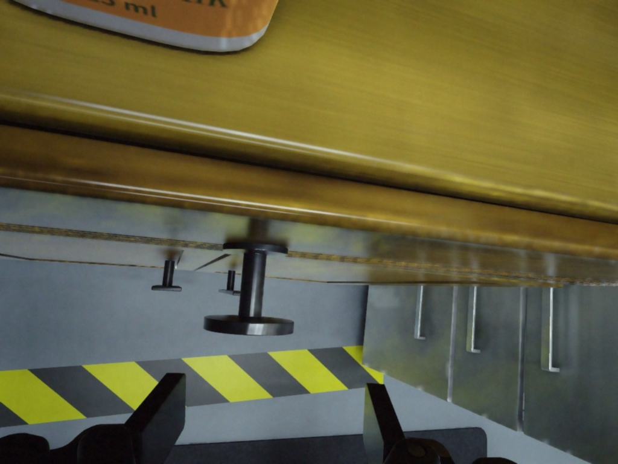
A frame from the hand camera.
Which is the more distant of the surface at <478, 436> and the surface at <14, 96>?

surface at <478, 436>

distance camera the surface at <200, 331>
I need it in mm.

837

the surface at <440, 75> further from lens than the surface at <168, 310>

no

